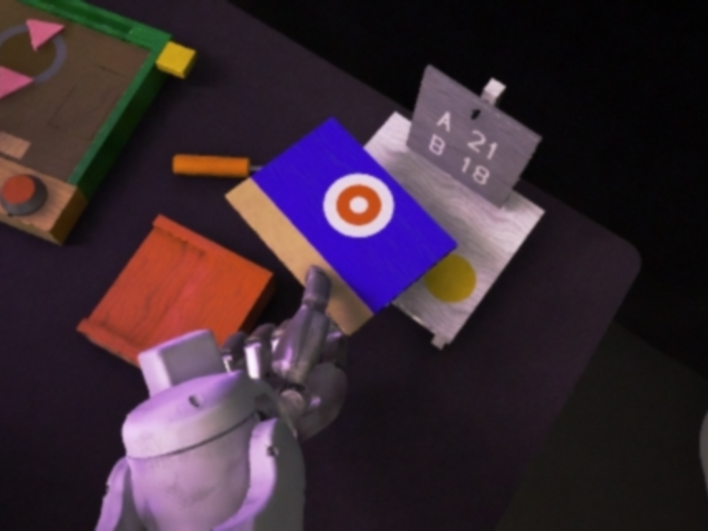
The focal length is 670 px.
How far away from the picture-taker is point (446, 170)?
2.195 feet

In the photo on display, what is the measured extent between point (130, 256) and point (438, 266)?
31.3cm

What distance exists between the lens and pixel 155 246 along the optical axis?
2.165ft

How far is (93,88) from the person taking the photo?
72.5cm

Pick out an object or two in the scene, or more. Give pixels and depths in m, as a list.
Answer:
- mecha [4, 90]: 0.713 m
- red tejo [20, 189]: 0.661 m
- slate [470, 155]: 0.628 m
- backboard [355, 208]: 0.597 m

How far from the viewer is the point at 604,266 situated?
714 millimetres

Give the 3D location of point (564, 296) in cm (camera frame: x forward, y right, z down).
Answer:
(69.9, 22.0, 3.2)

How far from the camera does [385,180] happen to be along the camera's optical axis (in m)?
0.607

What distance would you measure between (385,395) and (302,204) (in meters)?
0.202

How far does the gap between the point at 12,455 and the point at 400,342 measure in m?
0.371

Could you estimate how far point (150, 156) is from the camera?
0.737 metres

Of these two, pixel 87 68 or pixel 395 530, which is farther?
pixel 87 68

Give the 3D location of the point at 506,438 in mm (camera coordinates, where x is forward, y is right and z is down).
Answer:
(642, 146, 166)

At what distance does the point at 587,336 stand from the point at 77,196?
21.13 inches

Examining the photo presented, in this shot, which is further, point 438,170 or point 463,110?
point 438,170

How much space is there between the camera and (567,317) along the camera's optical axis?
0.691 m

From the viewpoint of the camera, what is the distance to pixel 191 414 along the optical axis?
37.1cm

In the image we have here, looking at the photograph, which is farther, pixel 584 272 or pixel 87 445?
pixel 584 272
